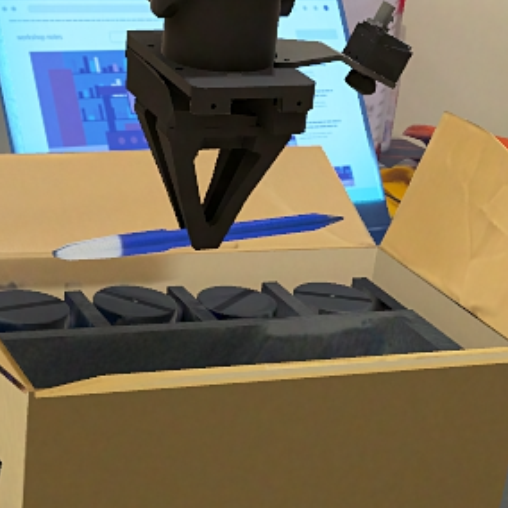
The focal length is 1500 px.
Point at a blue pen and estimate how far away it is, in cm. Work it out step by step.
Location: (118, 247)
Endpoints: (52, 254), (189, 237)
Apparent size = sqrt((189 - 52)^2 + (254 - 237)^2) = 138 px
Actual size: about 7.4 cm
Depth = focal length * actual size / apparent size = 1500 * 7.4 / 138 = 80.4 cm
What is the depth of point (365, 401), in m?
0.784
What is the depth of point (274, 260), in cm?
92.8
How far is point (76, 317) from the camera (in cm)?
86.3
